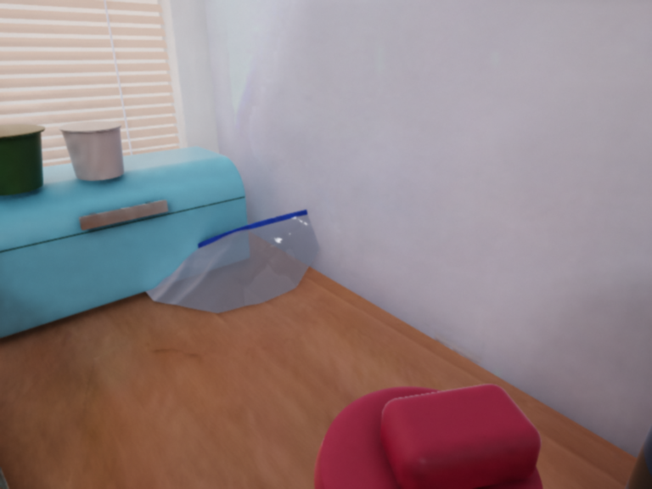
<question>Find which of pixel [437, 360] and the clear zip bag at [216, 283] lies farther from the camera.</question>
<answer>The clear zip bag at [216, 283]</answer>
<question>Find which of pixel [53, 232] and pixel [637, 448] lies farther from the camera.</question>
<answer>Pixel [53, 232]</answer>
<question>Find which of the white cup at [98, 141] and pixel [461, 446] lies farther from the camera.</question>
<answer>The white cup at [98, 141]</answer>
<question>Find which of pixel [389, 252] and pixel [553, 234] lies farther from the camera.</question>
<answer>Pixel [389, 252]</answer>
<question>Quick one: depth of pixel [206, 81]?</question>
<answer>About 857 millimetres</answer>
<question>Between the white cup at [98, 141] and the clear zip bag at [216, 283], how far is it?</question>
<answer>About 247 millimetres</answer>
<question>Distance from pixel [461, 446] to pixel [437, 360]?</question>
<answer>About 457 millimetres</answer>
